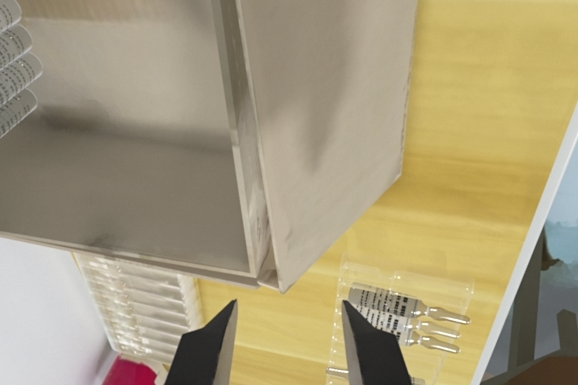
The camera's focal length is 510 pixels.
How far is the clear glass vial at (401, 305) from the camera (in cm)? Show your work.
Real span: about 9.3 cm
Endpoints: (348, 294), (470, 321)
Span in pixels = sqrt((470 - 348)^2 + (321 - 294)^2) = 125 px
Depth = focal length * real span / span in pixels = 510 * 9.3 / 125 = 37.9 cm
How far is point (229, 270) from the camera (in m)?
0.270
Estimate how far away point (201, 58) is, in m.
0.309
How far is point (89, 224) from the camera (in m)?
0.302
